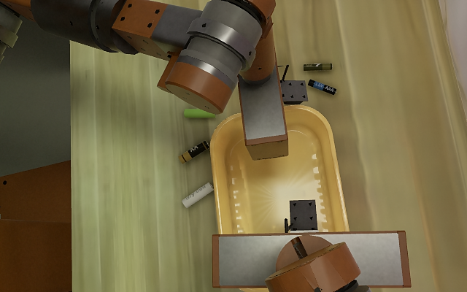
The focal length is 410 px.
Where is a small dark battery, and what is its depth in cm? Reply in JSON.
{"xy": [325, 66], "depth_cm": 63.3}
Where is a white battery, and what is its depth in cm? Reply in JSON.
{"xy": [194, 198], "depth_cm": 61.5}
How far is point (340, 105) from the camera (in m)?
0.627
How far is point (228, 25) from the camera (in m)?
0.276
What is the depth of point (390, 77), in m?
0.626
